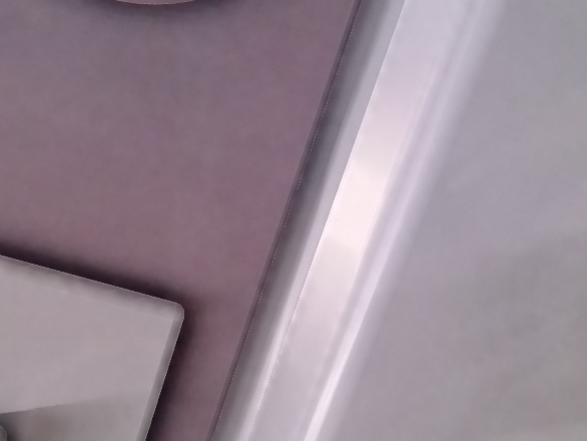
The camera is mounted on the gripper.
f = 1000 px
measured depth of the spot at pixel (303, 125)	15 cm
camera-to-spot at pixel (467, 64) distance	13 cm
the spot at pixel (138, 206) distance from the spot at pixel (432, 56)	5 cm
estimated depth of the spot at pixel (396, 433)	15 cm
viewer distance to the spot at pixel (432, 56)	13 cm
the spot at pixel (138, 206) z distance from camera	15 cm
